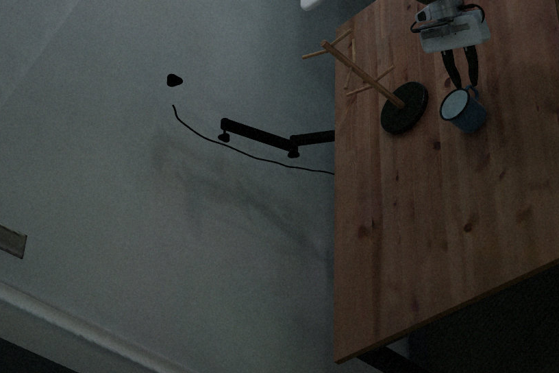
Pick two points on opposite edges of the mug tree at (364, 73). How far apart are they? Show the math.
Physical size ≈ 32.8 cm
Edges: (325, 39), (418, 120)
Size in the image = sqrt((418 - 325)^2 + (120 - 39)^2) = 123 px
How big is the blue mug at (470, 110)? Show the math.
Physical size ≈ 11.2 cm
Edges: (446, 95), (484, 119)
Size in the image = sqrt((484 - 446)^2 + (119 - 95)^2) = 45 px
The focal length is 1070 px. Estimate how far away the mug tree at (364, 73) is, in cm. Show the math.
Distance from the camera = focal length * physical size / size in the image = 1070 * 32.8 / 123 = 285.3 cm
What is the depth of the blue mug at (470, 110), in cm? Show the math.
Distance from the camera = focal length * physical size / size in the image = 1070 * 11.2 / 45 = 266.3 cm
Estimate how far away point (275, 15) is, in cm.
367.8
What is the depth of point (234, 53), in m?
3.407
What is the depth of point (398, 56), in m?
3.014
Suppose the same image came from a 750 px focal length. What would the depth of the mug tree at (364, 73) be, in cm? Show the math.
Distance from the camera = focal length * physical size / size in the image = 750 * 32.8 / 123 = 200.0 cm
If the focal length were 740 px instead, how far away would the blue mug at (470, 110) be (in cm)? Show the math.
Distance from the camera = focal length * physical size / size in the image = 740 * 11.2 / 45 = 184.2 cm
